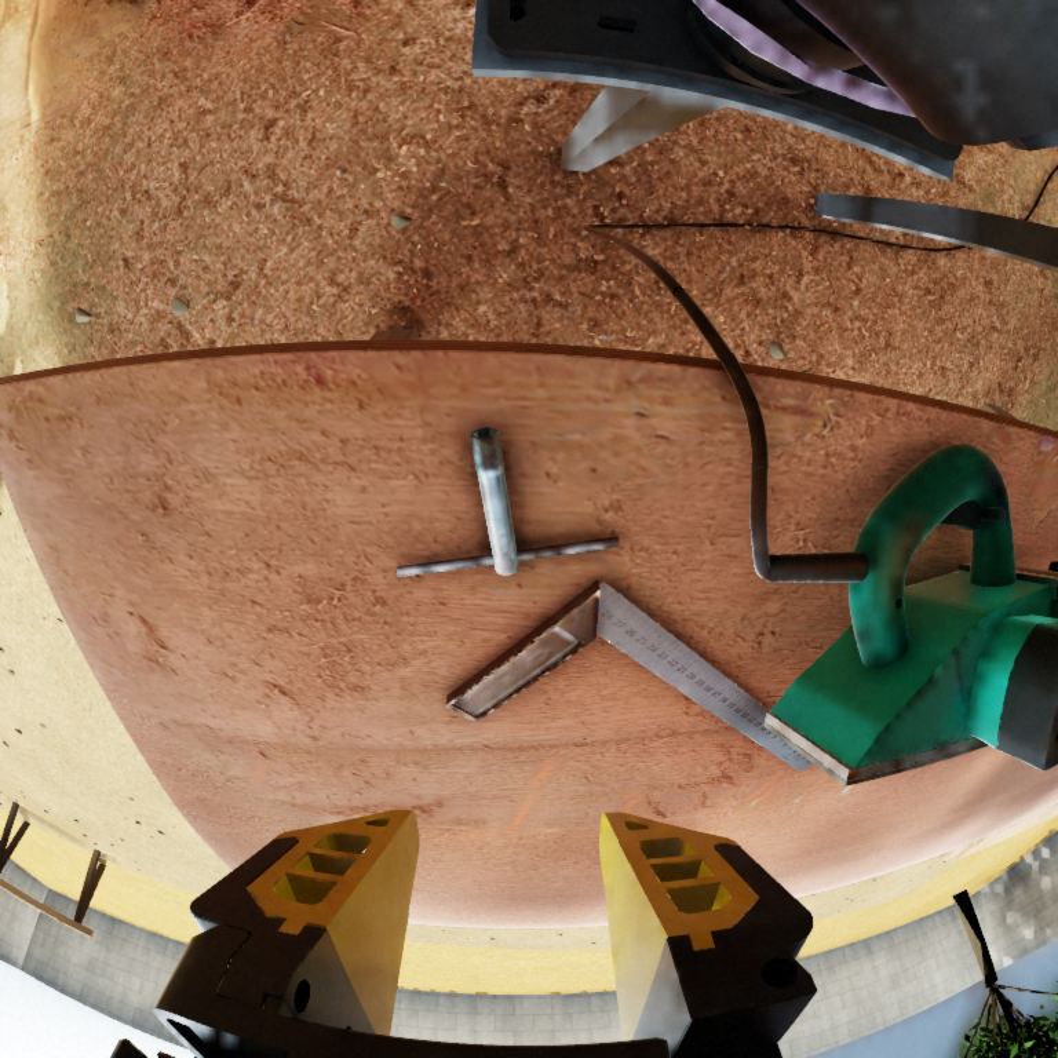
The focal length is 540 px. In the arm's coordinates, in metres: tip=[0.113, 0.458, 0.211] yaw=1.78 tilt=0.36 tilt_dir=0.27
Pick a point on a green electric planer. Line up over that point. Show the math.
Green electric planer: pixel (981, 679)
Going straight down, the gripper lands at: (510, 526)
Gap right in the image ≈ 0.221 m
Gap up in the image ≈ -0.027 m
Image right, in the arm's axes = (cos(yaw), sin(yaw)) = (cos(1.78), sin(1.78)) = (-0.208, 0.978)
Image up, in the arm's axes = (-sin(yaw), cos(yaw)) = (-0.978, -0.208)
Move = gap right × image right + gap up × image up = 0.221 × (-0.208, 0.978) + (-0.027) × (-0.978, -0.208) = (-0.020, 0.222) m
Target = tip + move = (0.113, 0.458) + (-0.020, 0.222) = (0.093, 0.680) m
Distance to move = √((-0.020)² + 0.222²) = 0.223 m
Lined up before moving (within 0.02 m)? 0.223 ≥ 0.02, so no
